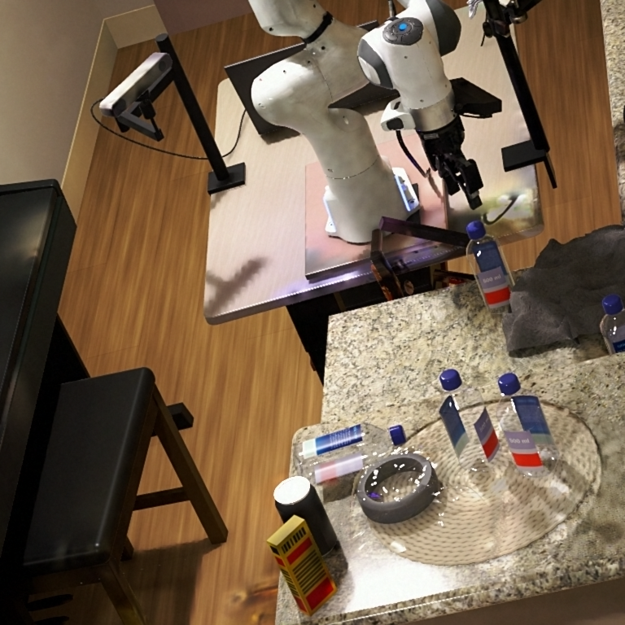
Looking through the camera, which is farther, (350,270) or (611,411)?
(350,270)

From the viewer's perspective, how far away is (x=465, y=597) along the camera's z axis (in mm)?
3313

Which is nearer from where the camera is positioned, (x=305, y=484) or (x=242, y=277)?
(x=305, y=484)

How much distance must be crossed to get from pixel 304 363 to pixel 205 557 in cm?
66.6

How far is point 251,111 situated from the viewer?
472.1 centimetres

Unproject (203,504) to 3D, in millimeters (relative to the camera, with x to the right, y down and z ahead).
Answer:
(-245, 429, 5089)

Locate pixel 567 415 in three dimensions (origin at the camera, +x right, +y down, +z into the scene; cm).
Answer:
(39.7, 16.0, 354.0)

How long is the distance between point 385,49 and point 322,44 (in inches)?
15.55

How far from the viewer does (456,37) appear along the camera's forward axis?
3.810 meters

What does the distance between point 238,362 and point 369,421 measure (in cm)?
200.9

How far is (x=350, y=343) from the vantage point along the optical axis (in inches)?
161.39

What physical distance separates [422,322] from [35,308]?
43.02 inches

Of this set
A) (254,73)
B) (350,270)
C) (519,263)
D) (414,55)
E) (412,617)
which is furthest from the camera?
(519,263)

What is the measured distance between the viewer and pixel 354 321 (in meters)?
4.149

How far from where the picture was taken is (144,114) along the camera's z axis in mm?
4236

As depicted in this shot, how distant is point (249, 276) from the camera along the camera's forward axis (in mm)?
4372

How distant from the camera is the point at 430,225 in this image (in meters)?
4.268
